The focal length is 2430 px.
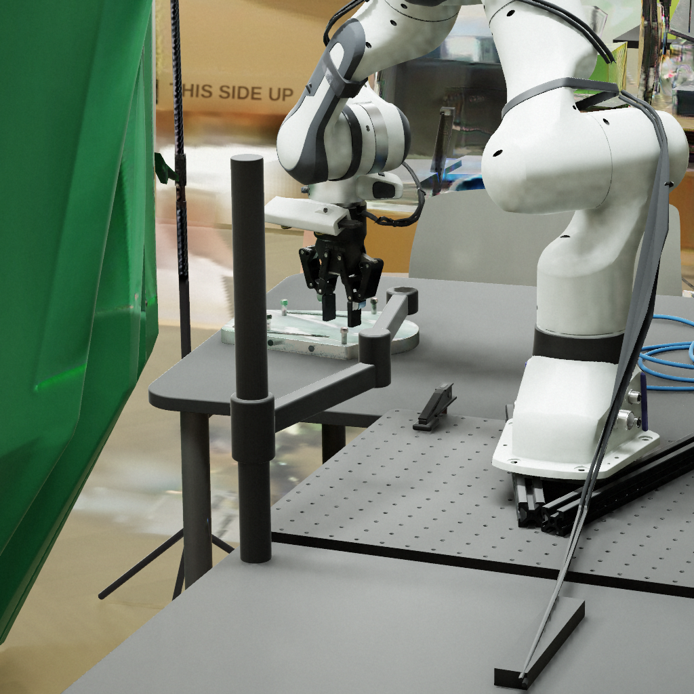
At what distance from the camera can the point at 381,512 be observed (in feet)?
9.124

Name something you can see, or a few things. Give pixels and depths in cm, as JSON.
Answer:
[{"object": "blue cable", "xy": [662, 348], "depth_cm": 344.8}]

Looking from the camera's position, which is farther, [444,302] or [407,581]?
[444,302]

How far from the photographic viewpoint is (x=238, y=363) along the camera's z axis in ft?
8.537

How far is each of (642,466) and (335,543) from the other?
15.61 inches

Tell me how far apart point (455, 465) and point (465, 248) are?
123.5 centimetres

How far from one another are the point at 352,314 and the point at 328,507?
2.119 ft

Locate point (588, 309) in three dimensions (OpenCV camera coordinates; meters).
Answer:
(0.277, -0.043, 2.788)

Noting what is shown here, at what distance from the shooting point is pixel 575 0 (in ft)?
9.245

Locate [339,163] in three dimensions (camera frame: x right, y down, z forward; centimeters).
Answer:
(-1.0, -24.2, 321.4)

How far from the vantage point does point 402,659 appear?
241.1 centimetres

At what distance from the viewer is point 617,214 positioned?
2782mm

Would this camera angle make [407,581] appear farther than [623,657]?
Yes

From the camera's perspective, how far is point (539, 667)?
93.42 inches

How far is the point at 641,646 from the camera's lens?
243.6cm

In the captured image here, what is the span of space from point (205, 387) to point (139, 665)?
0.944 metres

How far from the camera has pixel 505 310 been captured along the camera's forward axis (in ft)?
12.042

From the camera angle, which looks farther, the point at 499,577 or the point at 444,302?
the point at 444,302
